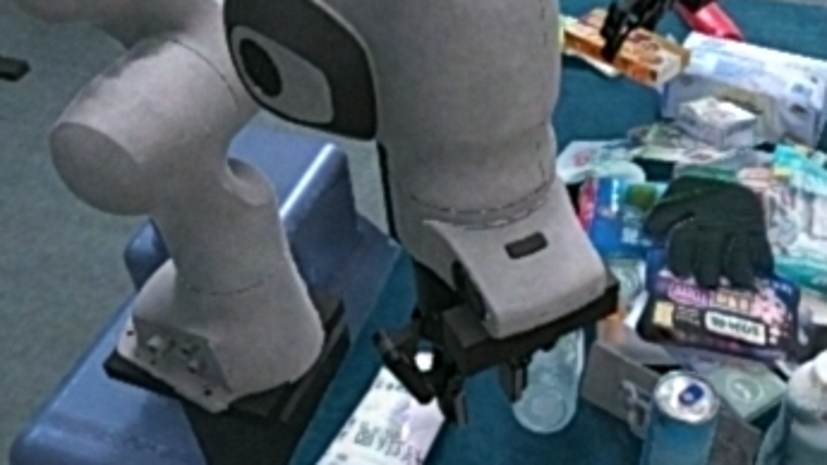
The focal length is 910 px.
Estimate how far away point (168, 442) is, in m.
1.340
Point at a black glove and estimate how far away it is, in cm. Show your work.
Location: (710, 233)
Endpoints: (642, 223), (766, 232)
Apparent size = sqrt((766 - 642)**2 + (232 - 223)**2) = 124 px
True size ~ 13.2 cm
Depth = focal length * true size / apparent size = 910 * 13.2 / 124 = 96.9 cm
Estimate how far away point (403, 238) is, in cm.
48.2
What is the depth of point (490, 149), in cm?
41.9
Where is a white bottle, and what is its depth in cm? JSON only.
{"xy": [809, 435], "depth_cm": 78.0}
